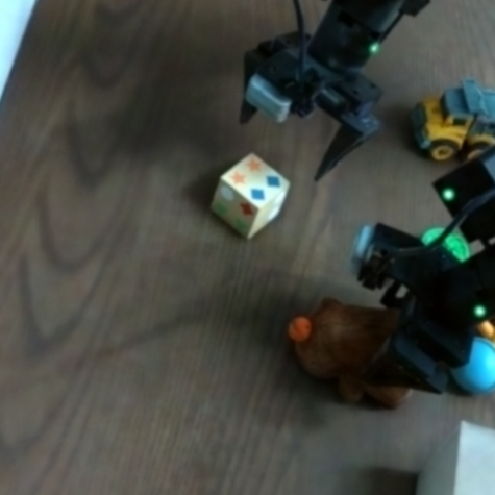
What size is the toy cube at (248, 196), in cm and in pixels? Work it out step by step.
Actual span ≈ 6.8 cm
Edges: (227, 222), (271, 169)
Span in pixels = √((271 − 227)² + (222 − 169)²) = 69 px
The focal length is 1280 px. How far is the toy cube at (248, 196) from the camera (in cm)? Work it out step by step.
Distance from the camera = focal length × actual span ÷ span in pixels = 1280 × 6.8 ÷ 69 = 126.1 cm
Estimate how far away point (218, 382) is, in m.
1.169
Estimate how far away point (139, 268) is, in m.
1.208
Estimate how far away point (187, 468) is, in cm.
111.4
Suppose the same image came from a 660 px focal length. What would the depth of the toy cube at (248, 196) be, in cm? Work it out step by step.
Distance from the camera = focal length × actual span ÷ span in pixels = 660 × 6.8 ÷ 69 = 65.0 cm
